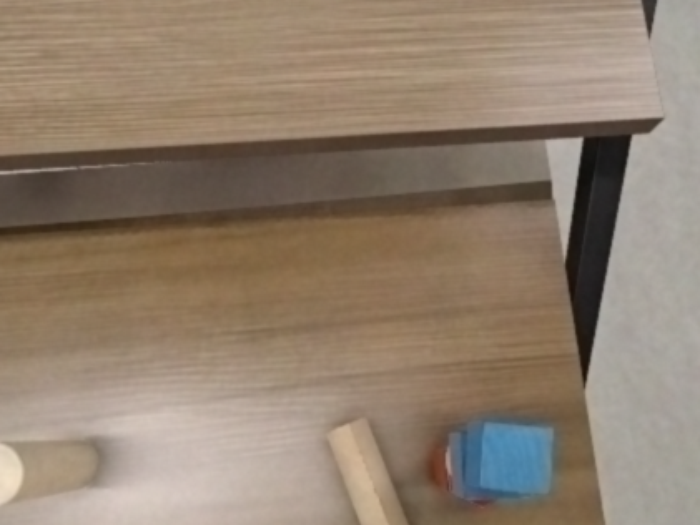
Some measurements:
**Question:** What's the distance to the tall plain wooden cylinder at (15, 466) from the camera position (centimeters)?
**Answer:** 27.0 centimeters

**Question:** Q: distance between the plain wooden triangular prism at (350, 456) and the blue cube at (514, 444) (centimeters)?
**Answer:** 13.2 centimeters

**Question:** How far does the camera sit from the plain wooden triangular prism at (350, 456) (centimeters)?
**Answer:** 34.9 centimeters

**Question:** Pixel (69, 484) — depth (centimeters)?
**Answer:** 32.1 centimeters

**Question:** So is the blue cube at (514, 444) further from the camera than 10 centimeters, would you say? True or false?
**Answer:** true

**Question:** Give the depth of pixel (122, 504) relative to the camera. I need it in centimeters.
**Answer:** 35.1 centimeters

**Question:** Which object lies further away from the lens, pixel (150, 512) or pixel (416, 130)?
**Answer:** pixel (150, 512)

